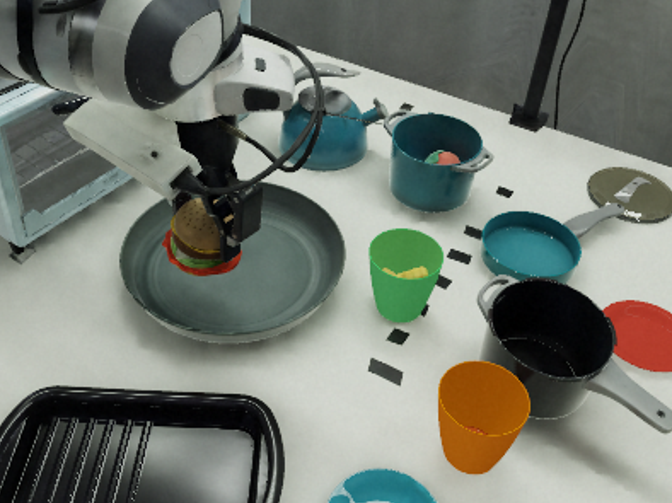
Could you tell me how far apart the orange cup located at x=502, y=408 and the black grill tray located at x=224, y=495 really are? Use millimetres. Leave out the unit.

260

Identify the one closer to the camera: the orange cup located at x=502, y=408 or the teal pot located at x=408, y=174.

orange cup

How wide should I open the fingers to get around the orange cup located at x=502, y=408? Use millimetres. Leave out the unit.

77

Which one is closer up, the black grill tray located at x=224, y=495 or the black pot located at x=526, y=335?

black grill tray

